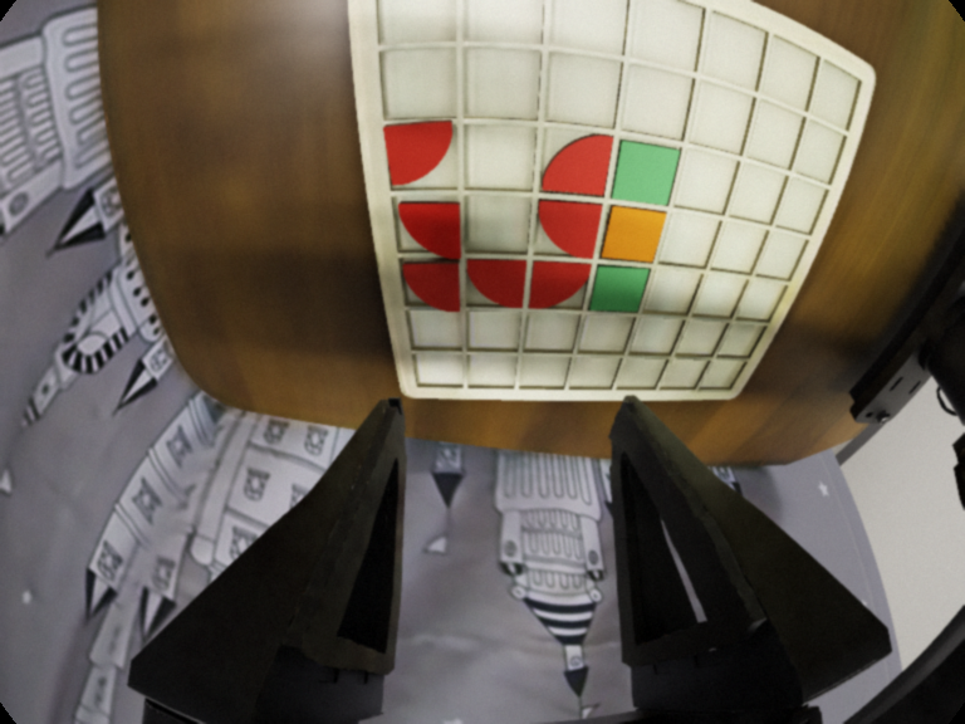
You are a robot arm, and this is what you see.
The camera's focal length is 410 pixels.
tool tip to the white grid board @ (726, 301) along axis ... 0.09 m.
remaining stroke from the jaw tips to point (455, 146) ... 0.09 m.
point (359, 126) forward distance from tips along the gripper's pointing direction ... 0.09 m.
forward gap from the fingertips along the gripper's pointing direction to point (361, 208) ... 0.10 m.
fingertip-to-white grid board @ (726, 301) lateral offset ... Right 0.12 m.
